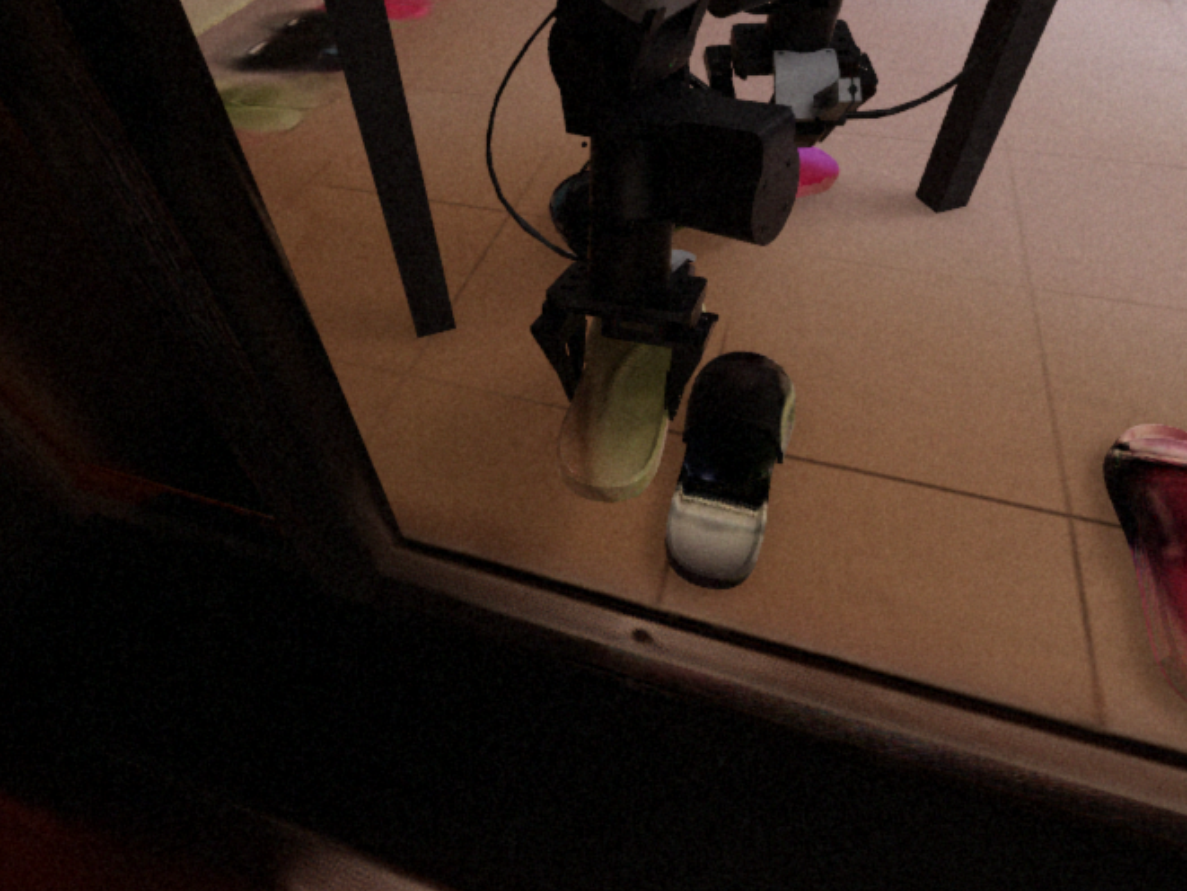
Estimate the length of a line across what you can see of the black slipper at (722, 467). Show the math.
Actual span ≈ 7.2 cm
Edges: (684, 458), (770, 480)
Apparent span = √((770 − 684)² + (480 − 458)²) = 89 px
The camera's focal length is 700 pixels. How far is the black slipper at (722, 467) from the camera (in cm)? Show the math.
Distance from the camera = focal length × actual span ÷ apparent span = 700 × 7.2 ÷ 89 = 56.6 cm
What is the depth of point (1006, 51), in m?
0.706
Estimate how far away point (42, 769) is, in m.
0.250
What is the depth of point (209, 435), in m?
0.466
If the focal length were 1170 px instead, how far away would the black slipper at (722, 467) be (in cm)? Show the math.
Distance from the camera = focal length × actual span ÷ apparent span = 1170 × 7.2 ÷ 89 = 94.7 cm
